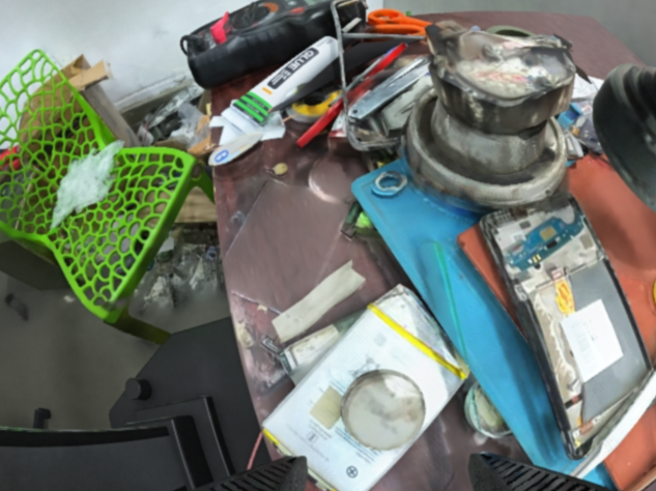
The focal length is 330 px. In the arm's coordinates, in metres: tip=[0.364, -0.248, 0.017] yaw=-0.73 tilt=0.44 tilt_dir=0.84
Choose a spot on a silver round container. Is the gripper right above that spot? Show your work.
Silver round container: at (378, 396)
Spot straight below the gripper: (385, 442)
Offset right in the picture ≈ -0.002 m
Offset up in the picture ≈ 0.022 m
Picture right, in the arm's axes = (cos(yaw), sin(yaw)) = (cos(-0.73), sin(-0.73)) = (0.745, -0.667)
Picture up, in the arm's axes = (-sin(yaw), cos(yaw)) = (0.667, 0.745)
Move = offset right × picture right + offset up × picture up = -0.002 × (0.745, -0.667) + 0.022 × (0.667, 0.745) = (0.013, 0.018) m
Goal = tip + move = (0.364, -0.248) + (0.013, 0.018) = (0.377, -0.230) m
Length of the move = √(0.013² + 0.018²) = 0.022 m
Lined up (within 0.02 m)? 0.022 ≥ 0.02, so no
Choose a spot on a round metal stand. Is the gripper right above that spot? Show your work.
Round metal stand: at (453, 167)
Spot straight below the gripper: (385, 442)
Offset right in the picture ≈ 0.041 m
Offset up in the picture ≈ 0.144 m
Picture right, in the arm's axes = (cos(yaw), sin(yaw)) = (cos(-0.73), sin(-0.73)) = (0.745, -0.667)
Picture up, in the arm's axes = (-sin(yaw), cos(yaw)) = (0.667, 0.745)
Move = offset right × picture right + offset up × picture up = 0.041 × (0.745, -0.667) + 0.144 × (0.667, 0.745) = (0.127, 0.080) m
Goal = tip + move = (0.364, -0.248) + (0.127, 0.080) = (0.491, -0.168) m
Length of the move = √(0.127² + 0.080²) = 0.150 m
Lined up (within 0.02 m)? 0.150 ≥ 0.02, so no
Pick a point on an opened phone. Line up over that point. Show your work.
Opened phone: at (586, 336)
Spot straight below the gripper: (385, 442)
Offset right in the picture ≈ 0.105 m
Offset up in the picture ≈ 0.043 m
Picture right, in the arm's axes = (cos(yaw), sin(yaw)) = (cos(-0.73), sin(-0.73)) = (0.745, -0.667)
Picture up, in the arm's axes = (-sin(yaw), cos(yaw)) = (0.667, 0.745)
Move = offset right × picture right + offset up × picture up = 0.105 × (0.745, -0.667) + 0.043 × (0.667, 0.745) = (0.107, -0.038) m
Goal = tip + move = (0.364, -0.248) + (0.107, -0.038) = (0.471, -0.286) m
Length of the move = √(0.107² + (-0.038)²) = 0.114 m
Lined up already (within 0.02 m)? 0.114 ≥ 0.02, so no
